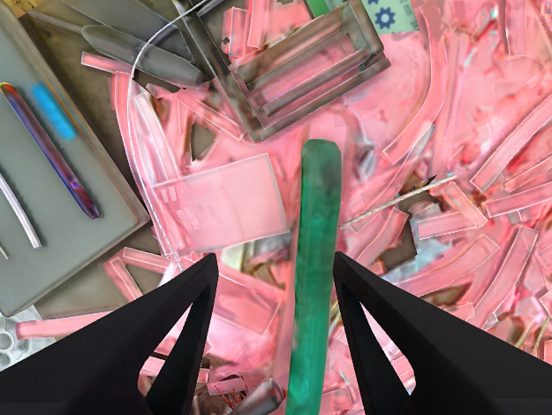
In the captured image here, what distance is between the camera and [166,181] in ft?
0.600

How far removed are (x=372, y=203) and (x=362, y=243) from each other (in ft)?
0.114

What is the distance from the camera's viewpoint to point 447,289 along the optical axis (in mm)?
191

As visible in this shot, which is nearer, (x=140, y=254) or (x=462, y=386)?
(x=462, y=386)

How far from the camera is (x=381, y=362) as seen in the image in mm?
81

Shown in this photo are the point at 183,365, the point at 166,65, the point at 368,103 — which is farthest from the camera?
the point at 368,103

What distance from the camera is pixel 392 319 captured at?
5.9cm

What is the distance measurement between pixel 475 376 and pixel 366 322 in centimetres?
5.5

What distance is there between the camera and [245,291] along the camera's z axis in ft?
0.620

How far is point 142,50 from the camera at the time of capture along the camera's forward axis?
15.3 centimetres

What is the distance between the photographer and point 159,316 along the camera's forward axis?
58mm

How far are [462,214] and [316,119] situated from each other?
0.479 feet

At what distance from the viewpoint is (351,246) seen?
0.618ft

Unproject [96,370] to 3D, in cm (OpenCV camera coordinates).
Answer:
(-3.2, 2.9, 3.9)

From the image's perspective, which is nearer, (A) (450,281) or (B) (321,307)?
(B) (321,307)

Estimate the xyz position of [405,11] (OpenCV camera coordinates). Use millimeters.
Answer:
(105, -158, 176)

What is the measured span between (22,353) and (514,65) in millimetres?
791
